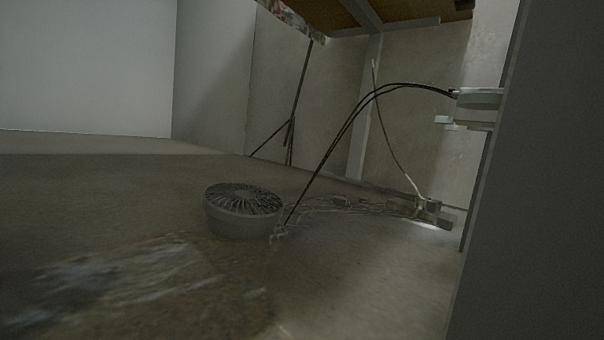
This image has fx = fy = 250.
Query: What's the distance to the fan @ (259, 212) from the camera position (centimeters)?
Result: 61 cm
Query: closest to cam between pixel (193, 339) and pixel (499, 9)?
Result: Pixel (193, 339)
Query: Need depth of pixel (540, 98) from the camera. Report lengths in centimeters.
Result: 20 cm
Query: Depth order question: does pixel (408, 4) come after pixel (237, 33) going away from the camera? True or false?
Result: False
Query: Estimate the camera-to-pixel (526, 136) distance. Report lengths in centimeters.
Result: 20 cm
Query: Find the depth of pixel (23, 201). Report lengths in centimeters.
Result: 62 cm
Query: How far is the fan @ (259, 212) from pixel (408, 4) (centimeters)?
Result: 106 cm
